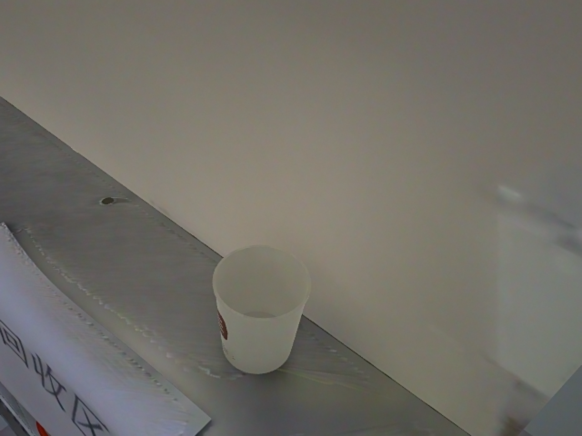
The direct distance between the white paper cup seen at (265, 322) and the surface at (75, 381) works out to 16.3 cm.
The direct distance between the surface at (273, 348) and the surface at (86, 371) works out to 14.4 cm.
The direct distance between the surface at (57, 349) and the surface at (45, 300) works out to 5.1 cm.
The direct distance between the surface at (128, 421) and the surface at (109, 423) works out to 2.4 cm.
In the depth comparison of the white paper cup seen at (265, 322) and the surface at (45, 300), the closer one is the white paper cup seen at (265, 322).
